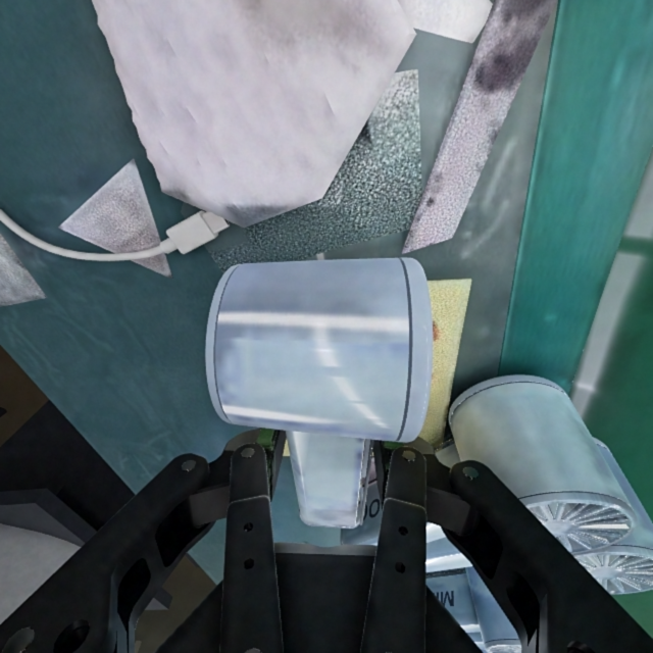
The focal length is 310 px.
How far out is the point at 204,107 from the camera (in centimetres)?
9.3

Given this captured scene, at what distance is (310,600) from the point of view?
0.237 feet

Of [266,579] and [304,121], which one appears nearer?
[266,579]

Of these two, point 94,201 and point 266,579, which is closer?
point 266,579

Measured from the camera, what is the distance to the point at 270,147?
10.1 cm

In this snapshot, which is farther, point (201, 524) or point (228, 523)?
point (201, 524)

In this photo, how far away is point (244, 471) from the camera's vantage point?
0.102 metres

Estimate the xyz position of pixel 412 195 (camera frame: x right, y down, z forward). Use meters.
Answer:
(0.032, -0.049, 0.118)

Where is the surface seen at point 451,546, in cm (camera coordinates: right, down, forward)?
(7.5, 13.2, 19.0)

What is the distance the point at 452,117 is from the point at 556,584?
0.432ft

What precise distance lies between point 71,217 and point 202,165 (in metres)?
0.068

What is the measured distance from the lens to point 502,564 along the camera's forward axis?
87mm

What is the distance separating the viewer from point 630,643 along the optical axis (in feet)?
0.207

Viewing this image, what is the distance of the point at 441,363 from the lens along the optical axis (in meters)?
0.160

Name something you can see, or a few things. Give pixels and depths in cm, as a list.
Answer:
- white cable plug (202,230): 12.2 cm
- pale blue fan (370,327): 7.9 cm
- white charging cable (35,241): 12.9 cm
- dark speckled scrap (345,216): 12.3 cm
- small speckled triangle (109,222): 12.7 cm
- long flat strip (508,51): 9.4 cm

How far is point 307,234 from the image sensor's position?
0.418 feet

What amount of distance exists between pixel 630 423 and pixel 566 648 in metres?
0.217

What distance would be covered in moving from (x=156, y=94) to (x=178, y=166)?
0.064 ft
